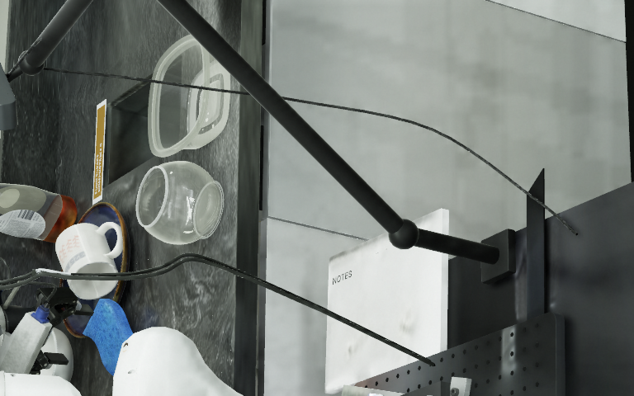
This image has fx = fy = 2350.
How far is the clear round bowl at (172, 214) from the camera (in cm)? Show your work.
Real size: about 13.3 cm
Edge pixels: (136, 202), (223, 202)
Apparent size = 223 - 136 = 87 px
Depth = focal length * real size / apparent size = 2350 * 13.3 / 87 = 359.3 cm
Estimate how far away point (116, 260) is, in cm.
372.4
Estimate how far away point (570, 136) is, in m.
3.860
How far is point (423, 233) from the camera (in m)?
2.992
